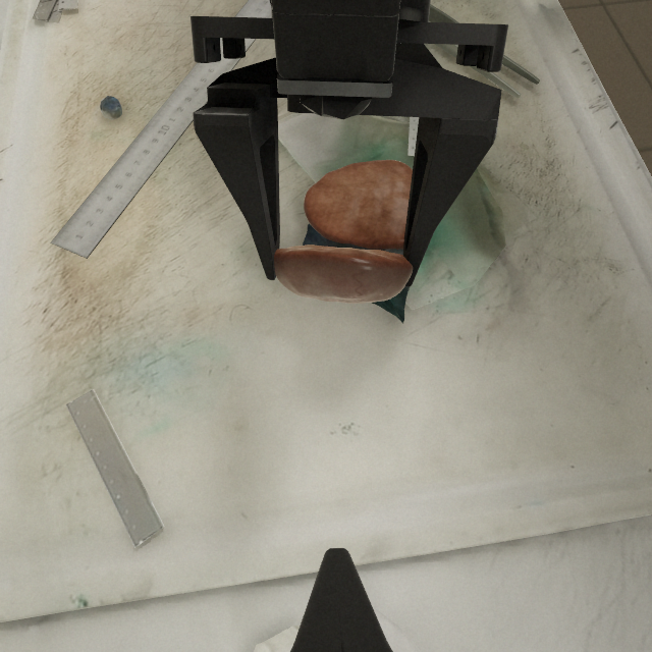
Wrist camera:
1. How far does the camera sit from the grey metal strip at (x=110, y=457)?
245 mm.
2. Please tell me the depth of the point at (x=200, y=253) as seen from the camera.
295 mm.
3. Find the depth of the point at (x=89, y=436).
250 mm.
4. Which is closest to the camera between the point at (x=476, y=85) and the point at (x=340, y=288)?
The point at (x=476, y=85).
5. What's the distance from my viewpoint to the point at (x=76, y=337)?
274 mm.
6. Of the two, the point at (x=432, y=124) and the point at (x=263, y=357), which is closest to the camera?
The point at (x=432, y=124).
